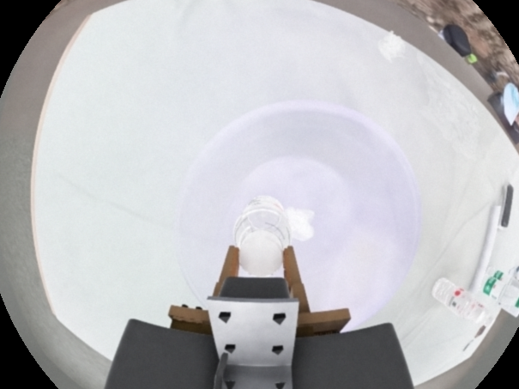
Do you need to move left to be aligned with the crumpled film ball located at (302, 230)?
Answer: No.
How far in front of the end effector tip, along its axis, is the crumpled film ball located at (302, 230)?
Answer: 0.122 m.
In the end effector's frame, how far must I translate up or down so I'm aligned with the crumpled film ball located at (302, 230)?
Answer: 0.086 m down.
